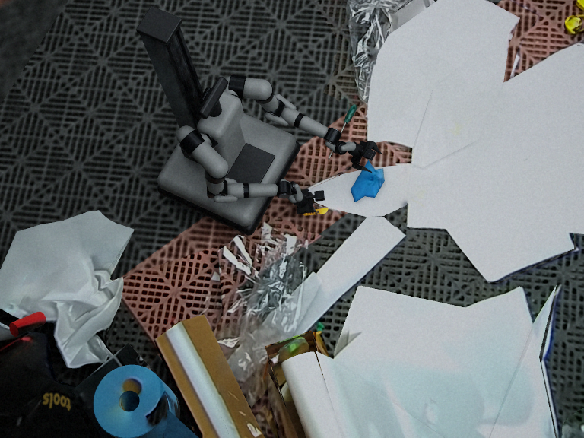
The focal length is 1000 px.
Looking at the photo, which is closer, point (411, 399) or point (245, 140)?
point (411, 399)

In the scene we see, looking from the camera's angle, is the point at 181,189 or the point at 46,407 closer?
the point at 46,407

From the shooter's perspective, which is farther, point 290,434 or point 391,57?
point 391,57

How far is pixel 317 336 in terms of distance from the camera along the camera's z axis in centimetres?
413.8

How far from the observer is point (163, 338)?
4139mm

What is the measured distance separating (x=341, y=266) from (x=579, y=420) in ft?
3.838

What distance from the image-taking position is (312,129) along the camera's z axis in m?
4.258

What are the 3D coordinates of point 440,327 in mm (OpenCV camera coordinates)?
(626, 456, 4208)

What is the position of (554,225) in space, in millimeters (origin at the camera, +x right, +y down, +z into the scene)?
(1144, 28, 4352)

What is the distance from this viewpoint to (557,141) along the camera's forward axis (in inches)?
176.82

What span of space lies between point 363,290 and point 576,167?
110.4 cm

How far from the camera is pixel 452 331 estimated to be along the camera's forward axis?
4.198 meters

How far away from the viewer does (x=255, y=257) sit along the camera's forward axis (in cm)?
433.5

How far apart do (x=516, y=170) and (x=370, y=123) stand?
2.270 feet

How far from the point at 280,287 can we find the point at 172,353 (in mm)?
547

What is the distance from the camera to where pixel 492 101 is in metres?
4.588

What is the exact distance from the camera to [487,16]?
462.6 cm
